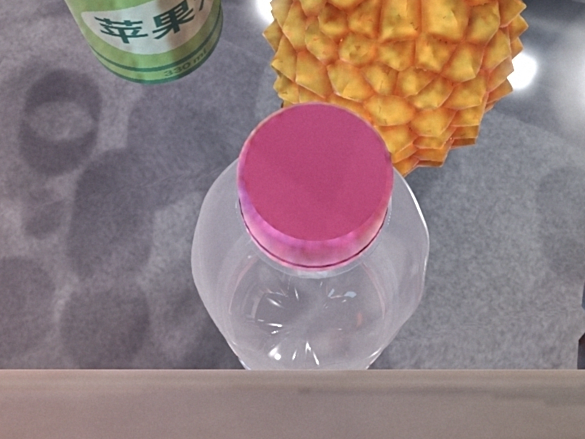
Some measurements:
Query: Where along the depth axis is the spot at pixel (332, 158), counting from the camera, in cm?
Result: 16 cm
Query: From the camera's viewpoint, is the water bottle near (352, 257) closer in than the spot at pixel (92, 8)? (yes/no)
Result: Yes
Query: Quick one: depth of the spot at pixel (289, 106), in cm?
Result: 16 cm
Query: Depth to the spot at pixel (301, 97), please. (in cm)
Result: 32 cm
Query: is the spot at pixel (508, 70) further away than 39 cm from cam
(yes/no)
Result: No
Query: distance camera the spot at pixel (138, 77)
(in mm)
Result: 388 mm
